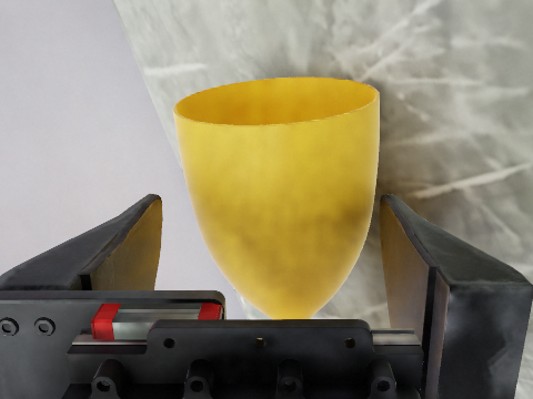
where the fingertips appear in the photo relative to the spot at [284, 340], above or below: above
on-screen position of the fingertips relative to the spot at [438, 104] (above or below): below
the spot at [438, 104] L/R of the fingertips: right
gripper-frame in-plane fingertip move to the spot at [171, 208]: left by 6.9 cm, then down by 3.6 cm
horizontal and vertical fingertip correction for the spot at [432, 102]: right by 6.4 cm, then up by 4.8 cm
